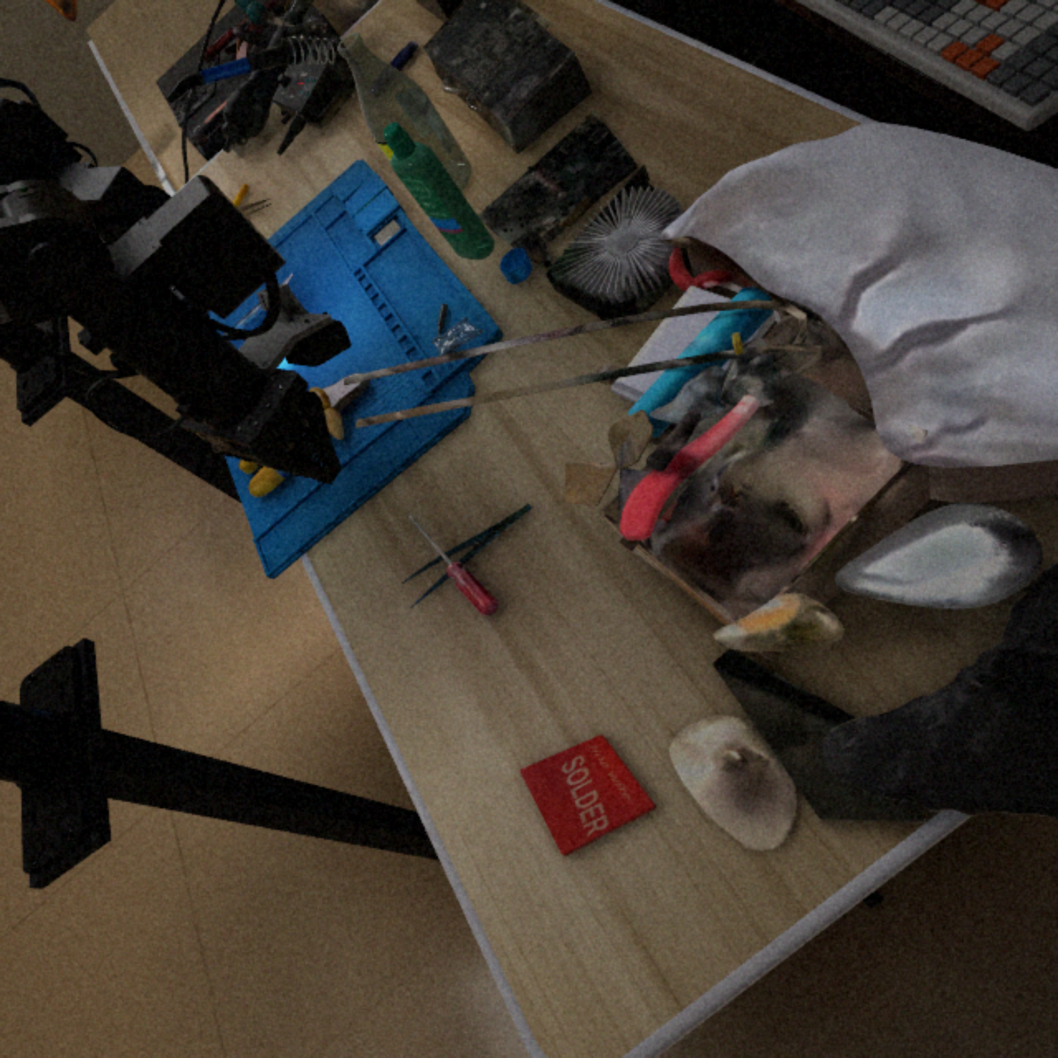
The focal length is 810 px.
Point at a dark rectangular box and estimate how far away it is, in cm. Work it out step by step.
Location: (480, 53)
Edges: (472, 110), (548, 21)
Size in pixels = sqrt((548 - 472)^2 + (110 - 21)^2) = 117 px
True size ≈ 11.4 cm
Distance from the camera = focal length * true size / size in pixels = 810 * 11.4 / 117 = 78.9 cm
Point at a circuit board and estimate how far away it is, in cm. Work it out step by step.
Location: (586, 176)
Edges: (509, 246), (616, 139)
Size in pixels = sqrt((616 - 509)^2 + (246 - 139)^2) = 151 px
True size ≈ 14.1 cm
Distance from the camera = focal length * true size / size in pixels = 810 * 14.1 / 151 = 75.6 cm
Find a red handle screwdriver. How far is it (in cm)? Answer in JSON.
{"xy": [473, 589], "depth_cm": 59.6}
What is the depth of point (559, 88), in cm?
79.4
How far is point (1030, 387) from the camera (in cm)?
41.4
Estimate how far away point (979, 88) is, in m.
0.697
